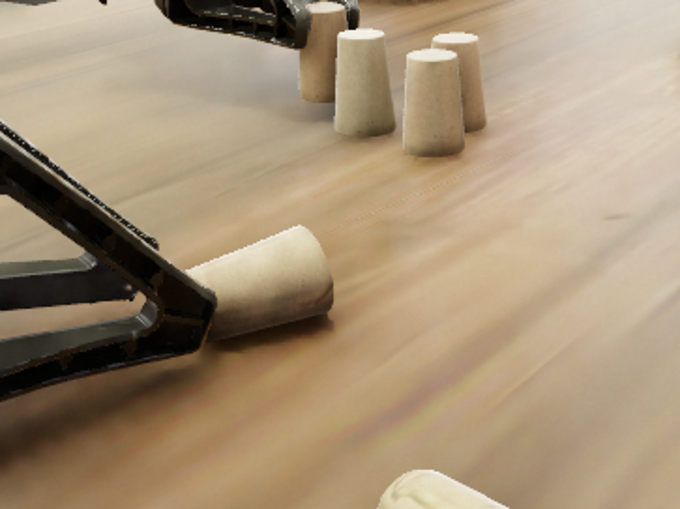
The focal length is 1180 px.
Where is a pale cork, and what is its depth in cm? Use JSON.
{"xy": [356, 94], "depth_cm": 39.7}
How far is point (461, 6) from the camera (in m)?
0.604
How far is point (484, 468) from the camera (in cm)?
22.0
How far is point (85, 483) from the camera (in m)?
0.217
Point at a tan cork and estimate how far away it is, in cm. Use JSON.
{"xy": [280, 270], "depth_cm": 26.4}
